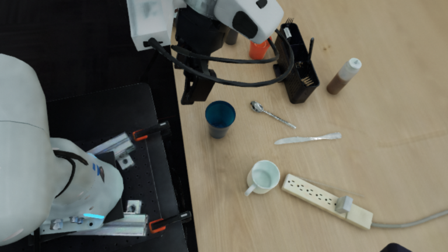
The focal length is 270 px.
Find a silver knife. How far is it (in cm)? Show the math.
Position in the image: (327, 136)
Opposite edges: (276, 141), (341, 135)
Size in pixels = √((341 − 276)² + (141 − 135)²) = 65 px
Physical size ≈ 22.3 cm
Depth = focal length × physical size ÷ size in pixels = 270 × 22.3 ÷ 65 = 92.6 cm
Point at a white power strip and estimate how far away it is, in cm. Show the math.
Position in the image: (326, 203)
Opposite edges: (284, 180), (371, 223)
Size in pixels = √((371 − 284)² + (223 − 180)²) = 97 px
Physical size ≈ 26.4 cm
Depth = focal length × physical size ÷ size in pixels = 270 × 26.4 ÷ 97 = 73.5 cm
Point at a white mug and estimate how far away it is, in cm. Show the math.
Position in the image: (263, 177)
Opposite edges: (262, 160), (262, 193)
Size in pixels = 193 − 160 = 33 px
Physical size ≈ 9.4 cm
Depth = focal length × physical size ÷ size in pixels = 270 × 9.4 ÷ 33 = 76.9 cm
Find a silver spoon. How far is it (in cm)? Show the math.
Position in the image: (255, 105)
Opposite edges: (250, 103), (296, 126)
Size in pixels = √((296 − 250)² + (126 − 103)²) = 51 px
Physical size ≈ 16.9 cm
Depth = focal length × physical size ÷ size in pixels = 270 × 16.9 ÷ 51 = 89.5 cm
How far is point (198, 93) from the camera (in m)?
0.382
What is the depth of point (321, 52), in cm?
102.0
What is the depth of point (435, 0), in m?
1.194
